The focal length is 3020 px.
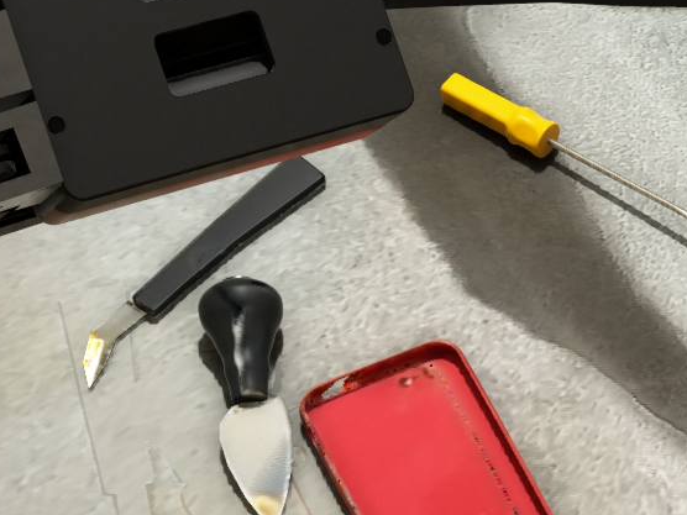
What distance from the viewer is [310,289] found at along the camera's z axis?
129.0 centimetres

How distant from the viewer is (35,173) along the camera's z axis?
874 mm

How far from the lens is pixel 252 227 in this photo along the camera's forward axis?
4.278ft

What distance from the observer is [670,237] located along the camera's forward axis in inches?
50.78

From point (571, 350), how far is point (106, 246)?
20.9 cm

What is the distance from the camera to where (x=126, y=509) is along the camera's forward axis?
123.5 cm

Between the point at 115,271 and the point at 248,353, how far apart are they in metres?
0.089

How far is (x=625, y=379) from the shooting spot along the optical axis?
49.22 inches

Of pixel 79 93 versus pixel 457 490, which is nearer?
pixel 79 93

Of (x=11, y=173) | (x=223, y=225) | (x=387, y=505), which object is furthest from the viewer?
(x=223, y=225)

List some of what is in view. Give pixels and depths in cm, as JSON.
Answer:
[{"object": "red phone case", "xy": [476, 505], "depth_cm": 121.9}, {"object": "slim knife", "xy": [199, 253], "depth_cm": 129.8}]

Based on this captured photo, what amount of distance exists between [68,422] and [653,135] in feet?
0.937

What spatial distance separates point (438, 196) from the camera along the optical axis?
4.307 ft

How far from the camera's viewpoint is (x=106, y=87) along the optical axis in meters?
0.889

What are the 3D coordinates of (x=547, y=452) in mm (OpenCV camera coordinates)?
(83, 80, 1233)

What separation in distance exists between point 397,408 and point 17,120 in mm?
404

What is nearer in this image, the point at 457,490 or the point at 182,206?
the point at 457,490

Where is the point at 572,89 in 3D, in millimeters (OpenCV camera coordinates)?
(102, -75, 1341)
